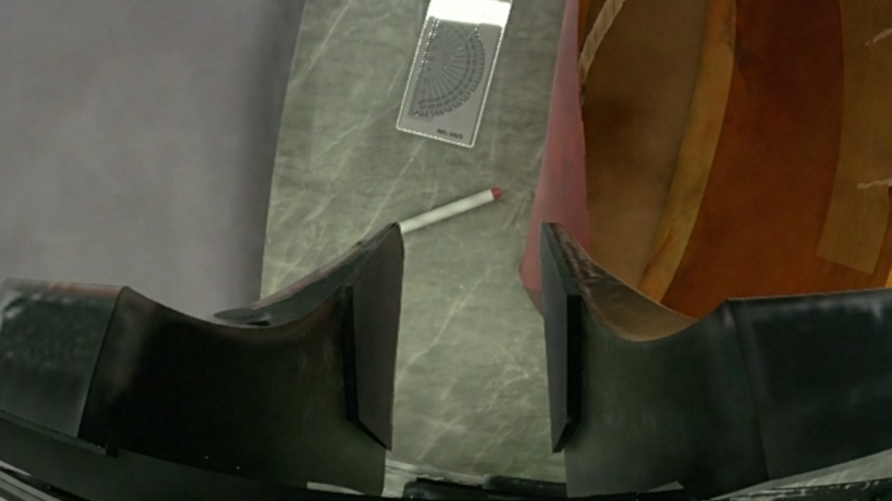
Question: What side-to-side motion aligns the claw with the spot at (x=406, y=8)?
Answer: 67 mm to the left.

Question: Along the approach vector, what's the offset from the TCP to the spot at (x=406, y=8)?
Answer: 311 mm.

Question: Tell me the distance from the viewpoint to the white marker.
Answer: 428 mm.

